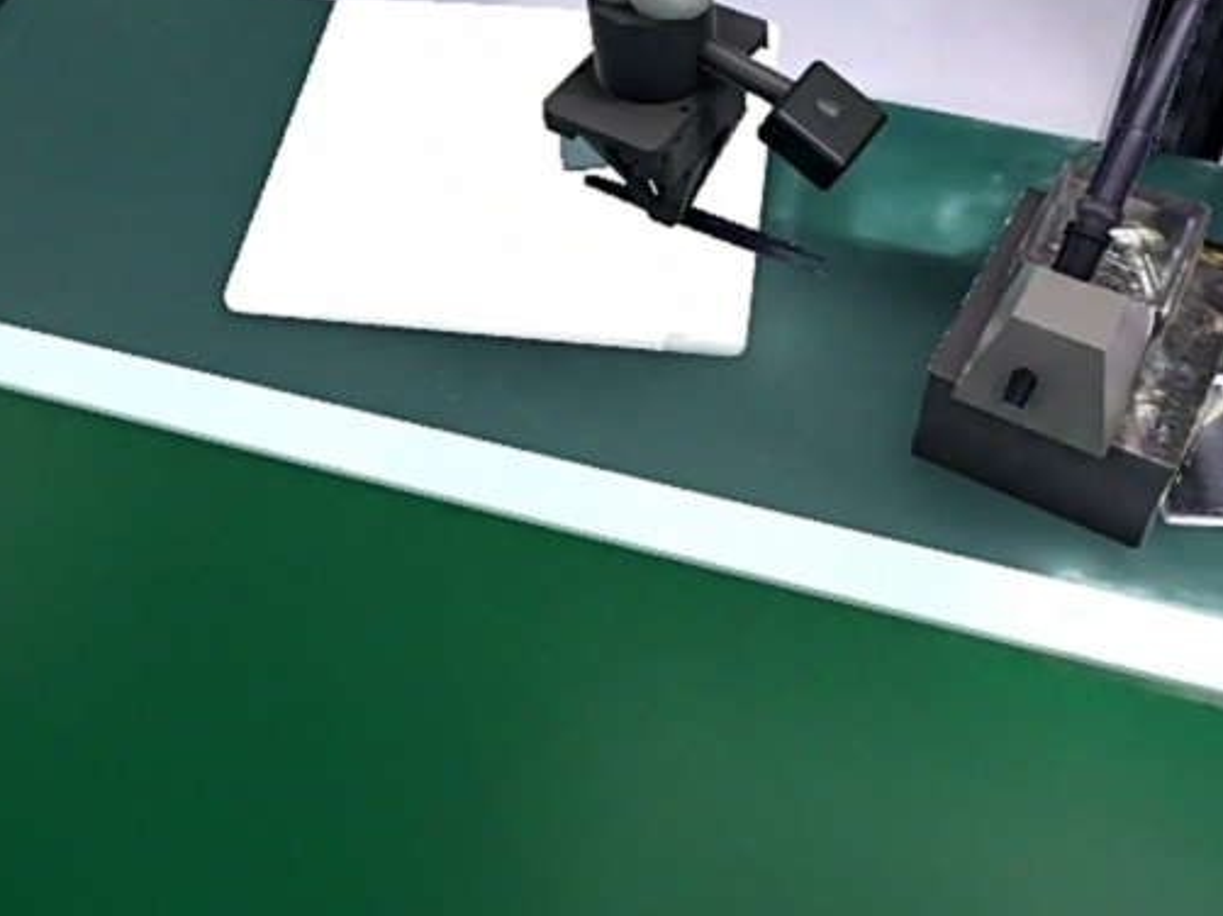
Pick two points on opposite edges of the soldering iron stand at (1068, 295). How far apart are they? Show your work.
Actual size ≈ 7.6 cm
Opposite edges: (1011, 269), (1161, 339)
Size in pixels = √((1161 - 1011)² + (339 - 269)²) = 166 px
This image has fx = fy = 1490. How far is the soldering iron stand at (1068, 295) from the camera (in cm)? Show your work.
Distance = focal length · actual size / size in pixels = 1490 · 7.6 / 166 = 68.2 cm
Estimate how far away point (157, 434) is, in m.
0.816
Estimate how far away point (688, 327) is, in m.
0.818
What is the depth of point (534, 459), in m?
0.782
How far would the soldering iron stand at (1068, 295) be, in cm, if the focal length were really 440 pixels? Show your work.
Distance = focal length · actual size / size in pixels = 440 · 7.6 / 166 = 20.1 cm
